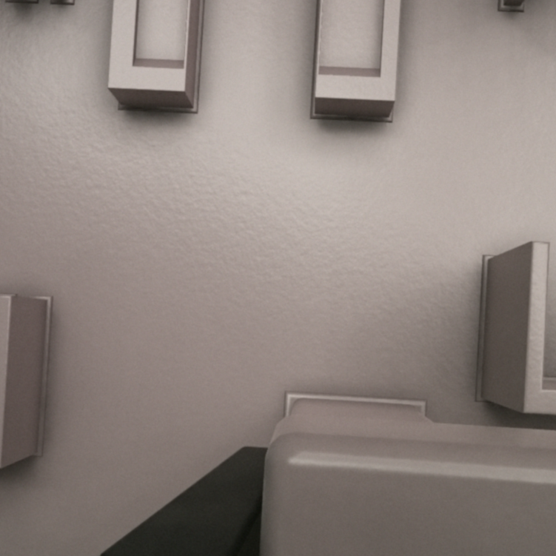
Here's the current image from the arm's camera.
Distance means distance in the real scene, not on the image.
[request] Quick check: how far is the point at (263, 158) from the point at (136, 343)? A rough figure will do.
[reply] I'd say 5 centimetres.
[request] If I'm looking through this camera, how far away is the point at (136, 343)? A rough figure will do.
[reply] Somewhere near 21 centimetres.
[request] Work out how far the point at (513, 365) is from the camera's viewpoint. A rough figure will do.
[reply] Its depth is about 17 centimetres.
